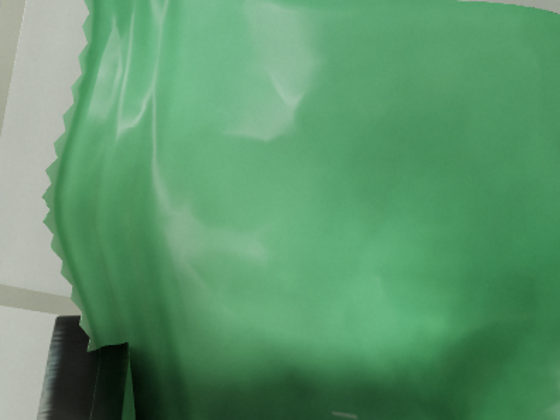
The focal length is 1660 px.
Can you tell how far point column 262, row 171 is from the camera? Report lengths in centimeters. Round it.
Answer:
approximately 15 centimeters
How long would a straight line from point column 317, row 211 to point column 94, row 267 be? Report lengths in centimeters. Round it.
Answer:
approximately 2 centimeters
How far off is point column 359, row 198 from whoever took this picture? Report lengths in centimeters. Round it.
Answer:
approximately 15 centimeters
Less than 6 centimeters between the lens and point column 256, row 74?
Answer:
no
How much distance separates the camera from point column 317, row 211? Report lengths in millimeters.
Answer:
approximately 147 millimeters
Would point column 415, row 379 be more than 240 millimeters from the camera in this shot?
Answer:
no
